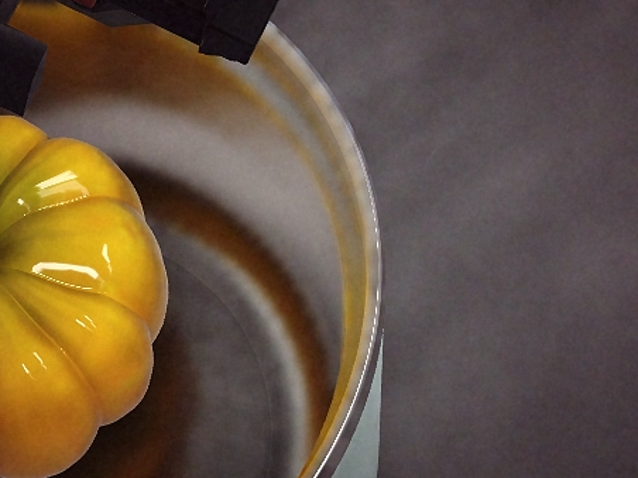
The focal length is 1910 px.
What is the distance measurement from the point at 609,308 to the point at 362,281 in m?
0.102

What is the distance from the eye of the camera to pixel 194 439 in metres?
0.435

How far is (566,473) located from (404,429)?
0.038 m

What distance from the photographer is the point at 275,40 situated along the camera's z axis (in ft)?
1.240

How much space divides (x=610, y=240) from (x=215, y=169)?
9.6 centimetres

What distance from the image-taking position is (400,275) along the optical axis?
1.498ft

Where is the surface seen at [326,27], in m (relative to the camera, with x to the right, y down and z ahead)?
(0.002, -0.054, 0.488)

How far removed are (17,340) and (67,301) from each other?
13 mm

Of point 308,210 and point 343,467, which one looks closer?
point 343,467

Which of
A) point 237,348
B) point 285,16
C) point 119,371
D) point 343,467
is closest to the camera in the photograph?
point 343,467

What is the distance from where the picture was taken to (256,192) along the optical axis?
1.434ft

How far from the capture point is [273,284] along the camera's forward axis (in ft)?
1.476

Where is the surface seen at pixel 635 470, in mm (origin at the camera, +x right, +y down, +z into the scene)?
(72, 52, 433)

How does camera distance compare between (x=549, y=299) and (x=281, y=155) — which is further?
(x=549, y=299)

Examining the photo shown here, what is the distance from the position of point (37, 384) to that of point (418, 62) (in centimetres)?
14.6

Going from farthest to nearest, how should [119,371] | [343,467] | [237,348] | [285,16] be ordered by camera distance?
[285,16] > [237,348] > [119,371] > [343,467]

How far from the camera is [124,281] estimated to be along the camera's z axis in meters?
0.402

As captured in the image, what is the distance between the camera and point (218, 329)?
0.447 m

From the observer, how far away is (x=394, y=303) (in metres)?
0.453

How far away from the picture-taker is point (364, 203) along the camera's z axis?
0.361 metres

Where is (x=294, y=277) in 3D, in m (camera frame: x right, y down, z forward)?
(-0.006, 0.009, 0.446)

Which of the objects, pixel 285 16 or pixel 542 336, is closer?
pixel 542 336

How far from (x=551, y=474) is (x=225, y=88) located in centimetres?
11.6
